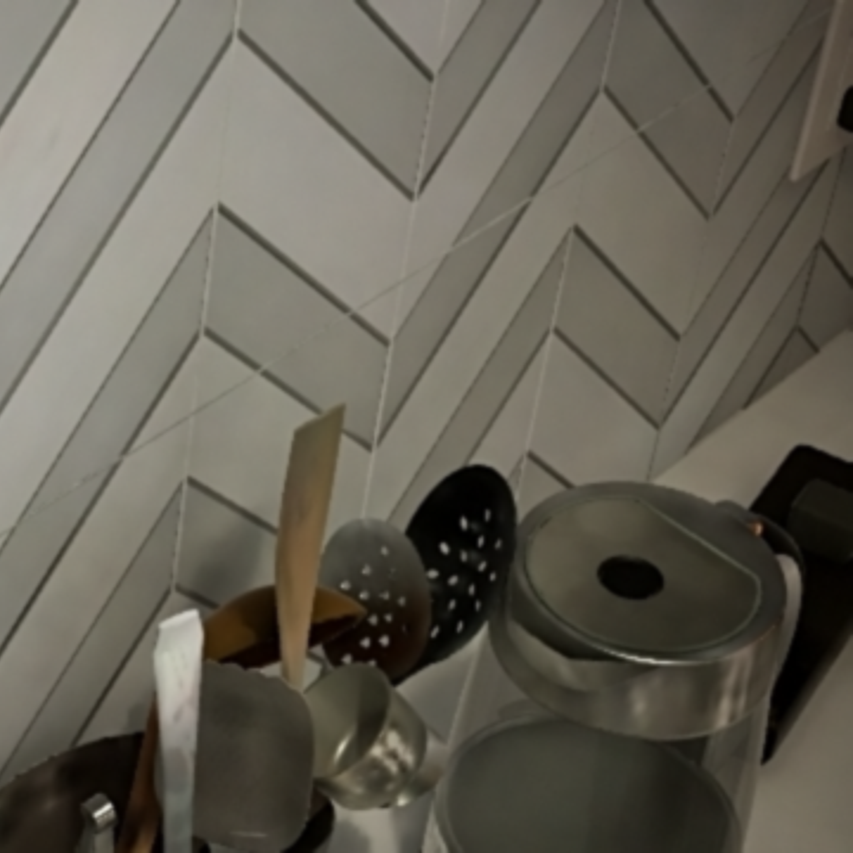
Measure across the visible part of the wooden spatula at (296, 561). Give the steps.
Actual size ≈ 10.9 cm
Edges: (282, 657), (319, 414)
Size in pixels = √((319 − 282)² + (657 − 414)²) = 246 px
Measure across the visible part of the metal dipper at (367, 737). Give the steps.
Actual size ≈ 6.6 cm
Edges: (360, 661), (375, 807)
Size in pixels = √((375 − 360)² + (807 − 661)²) = 147 px
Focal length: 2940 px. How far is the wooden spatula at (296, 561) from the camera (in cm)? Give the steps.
Depth = focal length × actual size / size in pixels = 2940 × 10.9 / 246 = 130.3 cm
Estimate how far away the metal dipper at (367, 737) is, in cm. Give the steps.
Depth = focal length × actual size / size in pixels = 2940 × 6.6 / 147 = 132.0 cm
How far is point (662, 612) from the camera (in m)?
1.299
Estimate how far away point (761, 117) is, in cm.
161.7
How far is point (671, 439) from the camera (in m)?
1.744
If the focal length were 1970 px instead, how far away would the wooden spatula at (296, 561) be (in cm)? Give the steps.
Depth = focal length × actual size / size in pixels = 1970 × 10.9 / 246 = 87.3 cm
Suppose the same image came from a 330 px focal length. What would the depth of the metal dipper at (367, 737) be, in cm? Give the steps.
Depth = focal length × actual size / size in pixels = 330 × 6.6 / 147 = 14.8 cm
